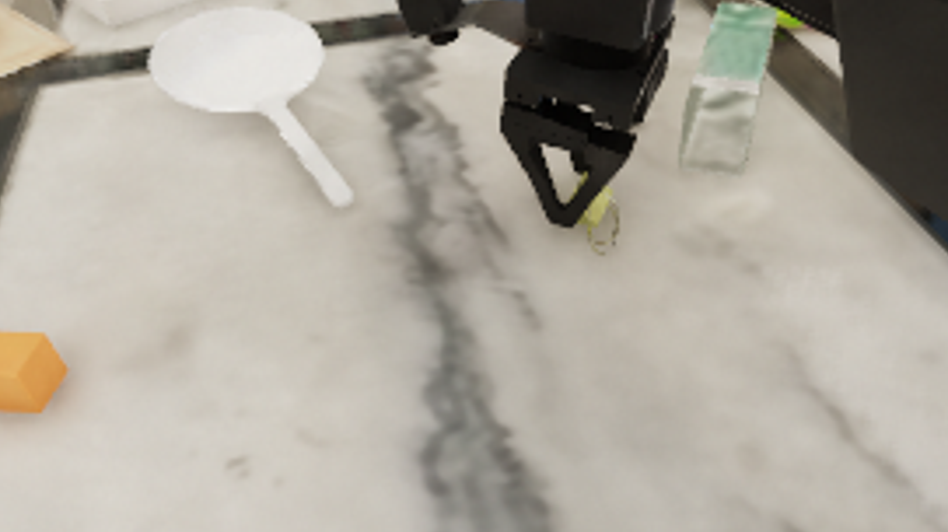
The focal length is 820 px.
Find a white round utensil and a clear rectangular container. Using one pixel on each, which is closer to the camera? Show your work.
White round utensil: pixel (211, 71), depth ≈ 59.8 cm
Clear rectangular container: pixel (711, 124), depth ≈ 49.0 cm
Comparison: 49.0 < 59.8
Closer to the camera: clear rectangular container
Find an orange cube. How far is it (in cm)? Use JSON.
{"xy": [8, 383], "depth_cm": 37.1}
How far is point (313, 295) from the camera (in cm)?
44.2
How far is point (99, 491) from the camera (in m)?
0.355
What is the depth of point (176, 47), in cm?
58.7
